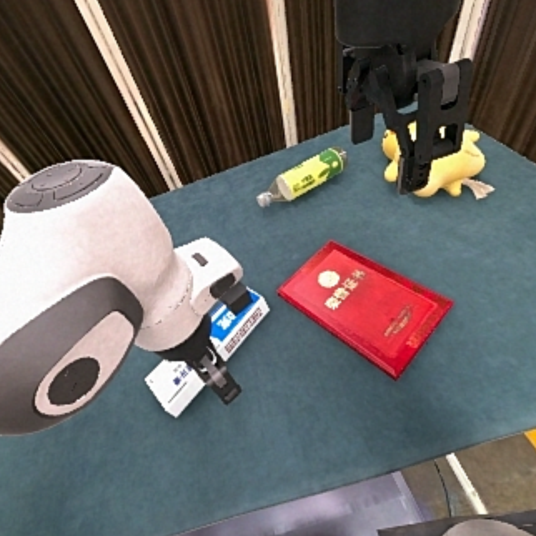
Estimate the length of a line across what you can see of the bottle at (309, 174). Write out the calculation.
Actual span ≈ 20.1 cm
Edges: (266, 198), (345, 155)
Span in the image = √((345 − 266)² + (198 − 155)²) = 90 px
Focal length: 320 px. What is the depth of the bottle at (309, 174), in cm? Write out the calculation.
Depth = focal length × actual span ÷ span in the image = 320 × 20.1 ÷ 90 = 71.5 cm
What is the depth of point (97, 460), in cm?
47.3
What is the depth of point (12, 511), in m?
0.46
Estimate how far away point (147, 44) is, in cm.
99.0
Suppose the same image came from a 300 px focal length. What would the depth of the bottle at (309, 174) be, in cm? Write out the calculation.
Depth = focal length × actual span ÷ span in the image = 300 × 20.1 ÷ 90 = 67.0 cm
